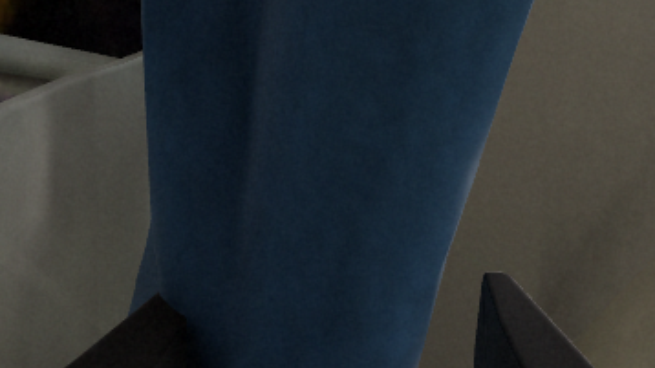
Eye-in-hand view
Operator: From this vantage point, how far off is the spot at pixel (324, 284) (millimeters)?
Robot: about 77 mm
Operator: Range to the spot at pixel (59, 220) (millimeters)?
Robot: about 1096 mm
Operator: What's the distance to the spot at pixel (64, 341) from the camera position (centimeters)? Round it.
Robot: about 114 cm
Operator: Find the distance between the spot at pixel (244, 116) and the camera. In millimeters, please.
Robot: about 91 mm
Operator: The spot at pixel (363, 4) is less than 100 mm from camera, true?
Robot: yes
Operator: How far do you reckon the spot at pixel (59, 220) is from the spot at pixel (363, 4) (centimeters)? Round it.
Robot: about 107 cm
